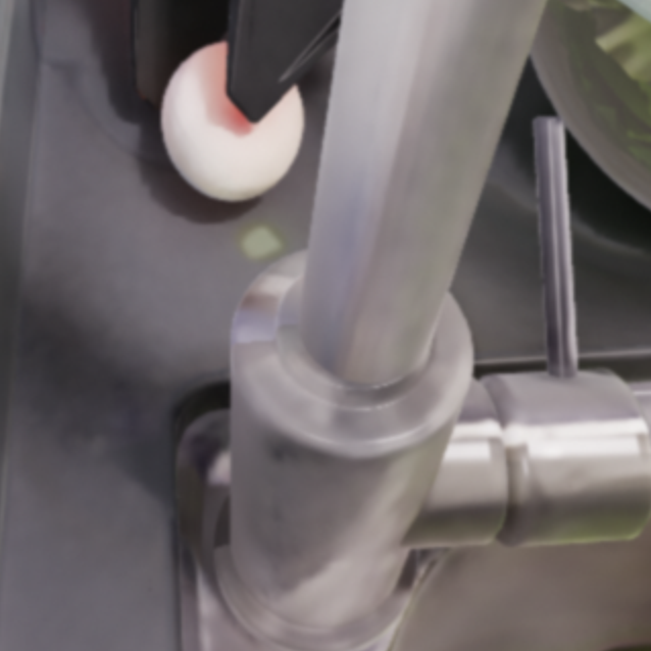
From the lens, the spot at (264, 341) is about 17.9 cm away.
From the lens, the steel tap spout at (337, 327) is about 15.9 cm away.
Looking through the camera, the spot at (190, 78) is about 27.1 cm away.
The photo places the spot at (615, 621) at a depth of 40.9 cm.
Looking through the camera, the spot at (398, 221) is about 13.4 cm away.
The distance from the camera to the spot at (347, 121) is 12.5 cm.
